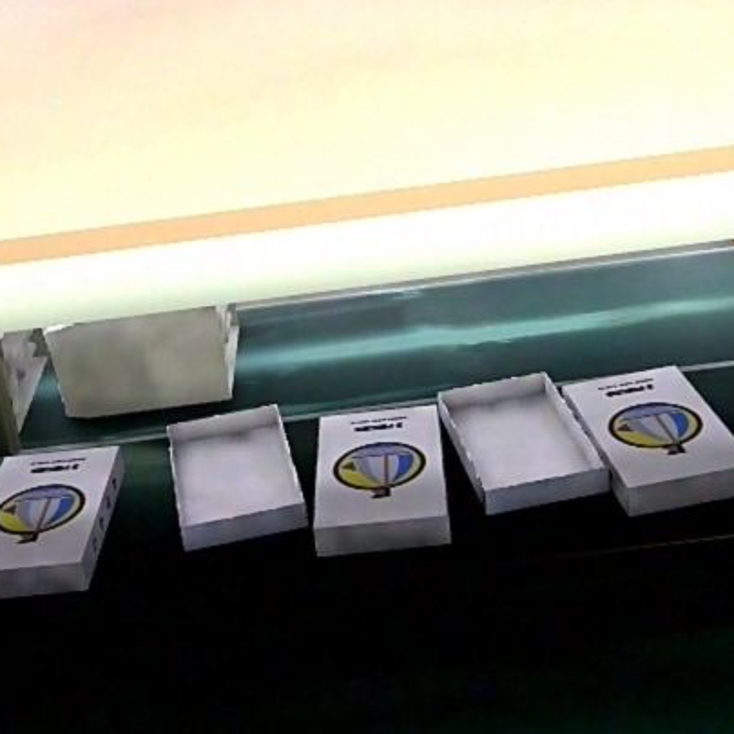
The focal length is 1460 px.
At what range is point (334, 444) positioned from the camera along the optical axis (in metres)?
1.322

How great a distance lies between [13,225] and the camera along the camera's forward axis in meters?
0.623

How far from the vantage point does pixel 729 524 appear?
1.189 m

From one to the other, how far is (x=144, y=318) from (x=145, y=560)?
31.4 cm

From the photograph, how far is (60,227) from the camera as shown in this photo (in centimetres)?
61.3

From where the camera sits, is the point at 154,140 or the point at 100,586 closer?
the point at 154,140

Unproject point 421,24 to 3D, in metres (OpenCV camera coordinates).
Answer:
(0.033, -0.204, 0.858)

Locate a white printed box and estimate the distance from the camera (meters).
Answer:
(64, 528), 1.251 meters

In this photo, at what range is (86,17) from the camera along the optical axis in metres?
0.996

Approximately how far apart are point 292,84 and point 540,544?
545mm

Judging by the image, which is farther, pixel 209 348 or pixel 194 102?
pixel 209 348

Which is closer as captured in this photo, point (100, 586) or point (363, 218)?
point (363, 218)

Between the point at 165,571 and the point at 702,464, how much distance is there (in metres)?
0.452

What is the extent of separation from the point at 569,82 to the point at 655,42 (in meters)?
0.076

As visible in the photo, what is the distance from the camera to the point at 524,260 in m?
0.614

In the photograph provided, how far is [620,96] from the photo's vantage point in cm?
68.1

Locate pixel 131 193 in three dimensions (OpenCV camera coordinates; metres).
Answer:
(-0.105, -0.077, 0.643)

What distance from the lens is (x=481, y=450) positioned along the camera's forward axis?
1.334 metres
